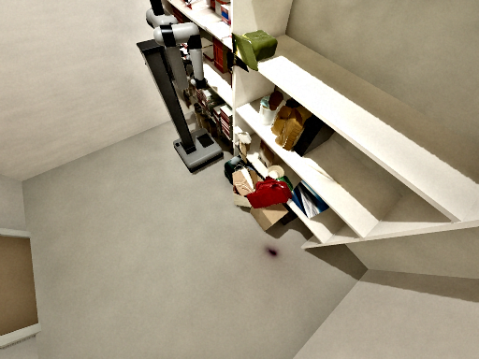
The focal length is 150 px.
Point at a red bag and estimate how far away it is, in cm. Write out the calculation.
Position in the image: (264, 189)
Endpoints: (247, 195), (287, 186)
Size in the image = √((287 − 247)² + (195 − 186)²) = 41 px
Actual size ≈ 34.9 cm
Depth = focal length × actual size ÷ size in the image = 150 × 34.9 ÷ 41 = 127.7 cm
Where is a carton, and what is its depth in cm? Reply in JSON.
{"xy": [267, 214], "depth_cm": 132.6}
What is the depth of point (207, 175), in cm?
193.6
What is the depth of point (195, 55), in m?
0.95
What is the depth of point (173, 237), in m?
1.58
